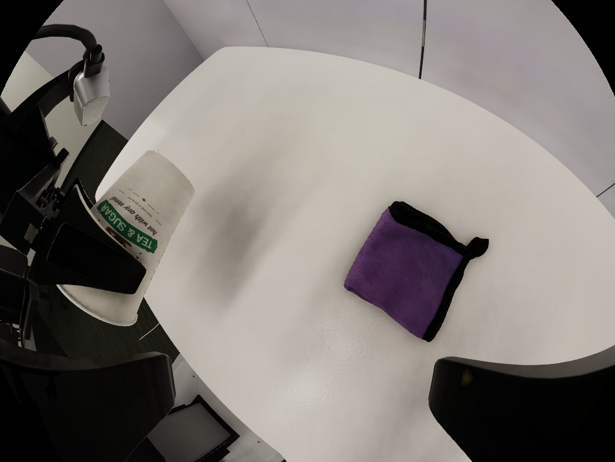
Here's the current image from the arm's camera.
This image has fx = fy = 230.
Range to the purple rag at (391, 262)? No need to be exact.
22 centimetres from the camera.
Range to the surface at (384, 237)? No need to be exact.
22 centimetres from the camera.
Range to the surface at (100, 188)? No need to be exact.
46 centimetres from the camera.
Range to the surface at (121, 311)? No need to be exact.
11 centimetres from the camera.
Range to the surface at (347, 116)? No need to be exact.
31 centimetres from the camera.
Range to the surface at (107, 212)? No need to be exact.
11 centimetres from the camera.
